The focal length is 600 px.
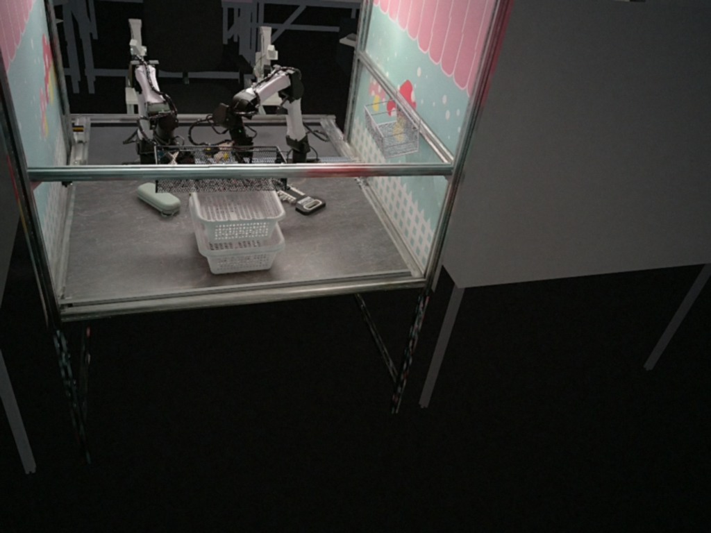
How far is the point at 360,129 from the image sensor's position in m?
2.73

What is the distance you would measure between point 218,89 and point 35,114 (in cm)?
216.2

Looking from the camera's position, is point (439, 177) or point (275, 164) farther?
point (439, 177)

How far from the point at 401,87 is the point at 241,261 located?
2.954ft

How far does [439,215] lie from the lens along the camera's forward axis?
1987 mm

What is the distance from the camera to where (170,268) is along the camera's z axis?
1948mm

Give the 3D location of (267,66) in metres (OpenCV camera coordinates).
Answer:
(-0.423, -0.965, 2.912)

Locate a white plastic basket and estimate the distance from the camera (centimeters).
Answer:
(266, 220), 184.5 centimeters

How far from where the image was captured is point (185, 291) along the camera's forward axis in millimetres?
1881

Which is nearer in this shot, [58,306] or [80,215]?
[58,306]

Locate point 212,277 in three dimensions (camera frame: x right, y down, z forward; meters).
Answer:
(-0.460, 0.037, 1.938)

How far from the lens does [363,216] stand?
235.2cm

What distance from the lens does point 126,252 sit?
1982 millimetres

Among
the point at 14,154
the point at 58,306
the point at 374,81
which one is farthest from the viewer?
the point at 374,81

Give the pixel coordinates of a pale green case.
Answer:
(148, 194)

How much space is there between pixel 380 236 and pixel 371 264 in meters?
0.18

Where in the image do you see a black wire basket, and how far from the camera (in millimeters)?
(282, 184), 1743 millimeters

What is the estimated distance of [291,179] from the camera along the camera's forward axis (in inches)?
98.75

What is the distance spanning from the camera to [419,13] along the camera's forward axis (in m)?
2.10

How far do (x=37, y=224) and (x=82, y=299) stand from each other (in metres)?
0.30
